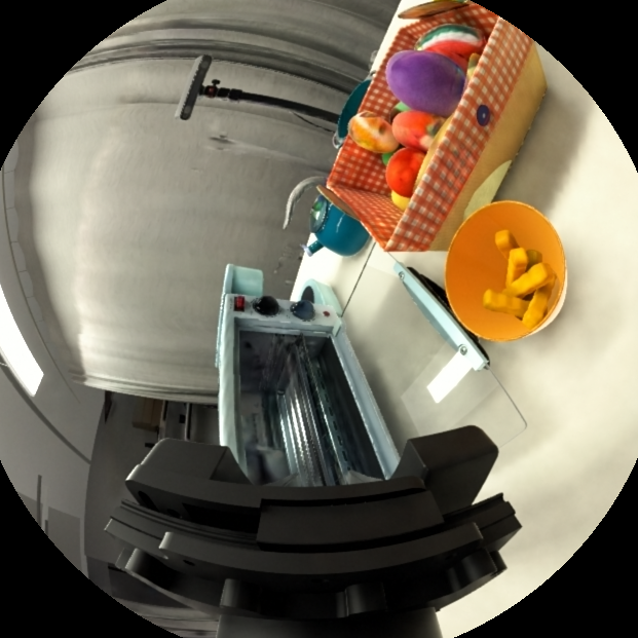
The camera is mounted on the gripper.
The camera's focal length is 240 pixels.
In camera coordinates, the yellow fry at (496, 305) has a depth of 0.129 m.
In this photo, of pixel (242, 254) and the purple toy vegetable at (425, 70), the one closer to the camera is the purple toy vegetable at (425, 70).
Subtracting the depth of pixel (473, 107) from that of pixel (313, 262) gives 0.496 m.
